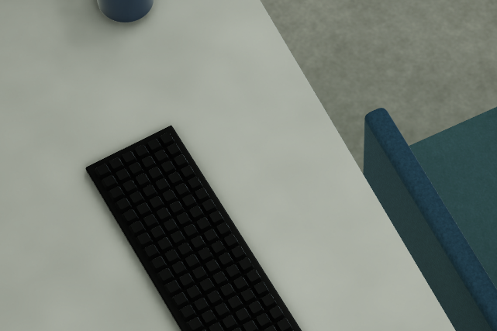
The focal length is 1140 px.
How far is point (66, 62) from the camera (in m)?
1.59
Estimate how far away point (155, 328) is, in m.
1.44
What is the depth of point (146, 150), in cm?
151.5
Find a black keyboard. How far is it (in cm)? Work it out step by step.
Position in the image: (184, 227)
Edges: (152, 283), (239, 232)
Apparent size = √((239 − 152)² + (283 − 232)²) = 101 px
Actual size ≈ 13.0 cm
Depth = focal length × actual size ÷ apparent size = 1140 × 13.0 ÷ 101 = 146.7 cm
